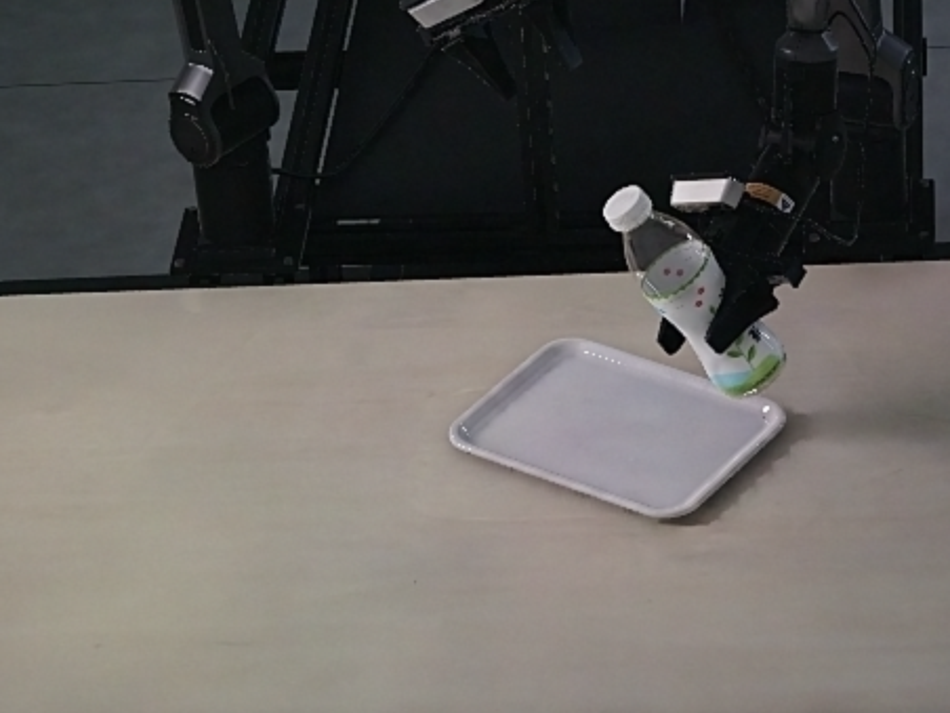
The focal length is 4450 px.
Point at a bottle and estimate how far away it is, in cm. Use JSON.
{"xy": [648, 245], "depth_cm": 385.3}
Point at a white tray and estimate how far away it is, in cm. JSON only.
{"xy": [673, 451], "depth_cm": 396.0}
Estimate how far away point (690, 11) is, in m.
4.656
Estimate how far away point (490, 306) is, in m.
4.180
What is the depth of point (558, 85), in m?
4.542
